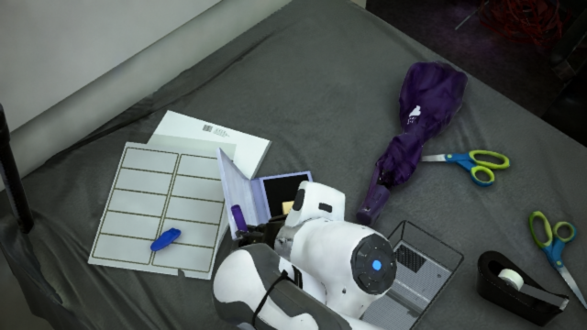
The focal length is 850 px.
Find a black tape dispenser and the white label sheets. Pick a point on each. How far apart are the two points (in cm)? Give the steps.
Black tape dispenser: at (538, 306), depth ≈ 142.3 cm
White label sheets: at (175, 175), depth ≈ 161.1 cm
Difference across the image ≈ 66.8 cm
Depth difference = 161.1 − 142.3 = 18.8 cm
Total distance = √(difference across the image² + depth difference²) = √(66.8² + 18.8²) = 69.4 cm
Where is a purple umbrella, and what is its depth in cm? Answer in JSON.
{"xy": [426, 105], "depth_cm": 166.7}
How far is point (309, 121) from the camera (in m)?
1.72
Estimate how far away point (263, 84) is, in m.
1.77
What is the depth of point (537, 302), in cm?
142.8
